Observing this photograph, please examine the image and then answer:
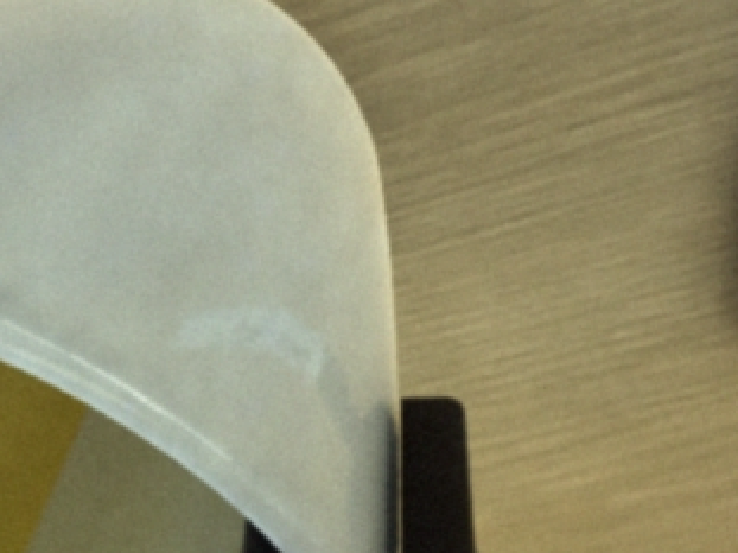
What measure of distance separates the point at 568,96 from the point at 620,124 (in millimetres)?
13

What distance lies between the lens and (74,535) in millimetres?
154

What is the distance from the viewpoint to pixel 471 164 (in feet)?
0.67

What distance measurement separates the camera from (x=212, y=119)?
100 millimetres

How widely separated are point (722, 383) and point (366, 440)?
165mm

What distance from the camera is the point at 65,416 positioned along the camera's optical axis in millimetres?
167

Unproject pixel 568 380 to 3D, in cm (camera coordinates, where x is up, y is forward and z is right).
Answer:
(-2.6, 23.7, 5.0)

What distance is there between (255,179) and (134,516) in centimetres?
8.1

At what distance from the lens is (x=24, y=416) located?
0.16 meters

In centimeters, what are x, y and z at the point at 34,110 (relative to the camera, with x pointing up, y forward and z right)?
(1.5, 8.5, -2.9)

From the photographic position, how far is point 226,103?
4.11 inches

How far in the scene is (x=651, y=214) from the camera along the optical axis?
205 mm

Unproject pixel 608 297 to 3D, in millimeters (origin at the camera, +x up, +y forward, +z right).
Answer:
(-5, 220, 56)

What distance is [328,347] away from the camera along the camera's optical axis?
91 mm

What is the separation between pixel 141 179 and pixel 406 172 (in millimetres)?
126

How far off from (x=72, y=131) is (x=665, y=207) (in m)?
0.15

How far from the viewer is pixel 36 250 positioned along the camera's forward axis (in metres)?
0.07

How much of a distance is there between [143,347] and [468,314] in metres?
0.16
